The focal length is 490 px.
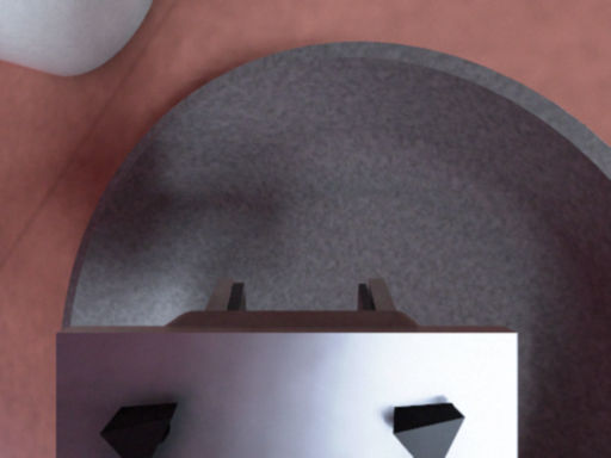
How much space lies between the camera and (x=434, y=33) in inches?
10.40

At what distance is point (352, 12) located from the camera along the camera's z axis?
11.24 inches

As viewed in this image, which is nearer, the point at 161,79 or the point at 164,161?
the point at 164,161

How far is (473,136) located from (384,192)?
62 millimetres

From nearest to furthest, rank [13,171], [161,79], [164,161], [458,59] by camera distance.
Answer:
[458,59] < [164,161] < [161,79] < [13,171]

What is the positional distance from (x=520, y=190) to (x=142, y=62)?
0.27 meters

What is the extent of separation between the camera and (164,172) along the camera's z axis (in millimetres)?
279

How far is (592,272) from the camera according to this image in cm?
20.4

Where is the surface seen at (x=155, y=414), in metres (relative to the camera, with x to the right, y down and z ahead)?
(-0.008, 0.010, 0.028)

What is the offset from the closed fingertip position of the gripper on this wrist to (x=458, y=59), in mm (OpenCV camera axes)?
(62, -87, 62)

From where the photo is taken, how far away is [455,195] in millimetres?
245

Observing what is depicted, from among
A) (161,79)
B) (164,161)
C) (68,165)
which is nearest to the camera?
(164,161)

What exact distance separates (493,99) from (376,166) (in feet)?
0.26

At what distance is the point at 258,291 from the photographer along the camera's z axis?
300 millimetres

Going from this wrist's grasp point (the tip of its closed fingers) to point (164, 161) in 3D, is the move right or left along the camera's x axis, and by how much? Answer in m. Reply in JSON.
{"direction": "left", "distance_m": 0.077}

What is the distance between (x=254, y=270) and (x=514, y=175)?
0.16 meters

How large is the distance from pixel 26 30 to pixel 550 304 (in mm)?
338

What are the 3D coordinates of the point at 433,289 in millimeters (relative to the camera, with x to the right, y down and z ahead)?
(66, 31, 255)

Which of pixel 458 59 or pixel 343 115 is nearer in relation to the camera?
pixel 458 59

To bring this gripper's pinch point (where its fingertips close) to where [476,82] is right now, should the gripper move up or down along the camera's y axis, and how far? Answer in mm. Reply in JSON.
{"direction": "up", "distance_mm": 77}

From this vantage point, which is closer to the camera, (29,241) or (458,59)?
(458,59)

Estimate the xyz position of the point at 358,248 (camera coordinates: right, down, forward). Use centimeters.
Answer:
(2.9, 1.1, 27.3)

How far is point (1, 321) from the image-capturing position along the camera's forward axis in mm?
412

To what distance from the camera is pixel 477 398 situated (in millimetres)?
29

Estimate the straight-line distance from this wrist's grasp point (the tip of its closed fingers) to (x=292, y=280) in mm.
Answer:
157

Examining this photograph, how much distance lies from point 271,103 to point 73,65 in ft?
0.65

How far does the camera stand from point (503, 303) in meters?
0.24
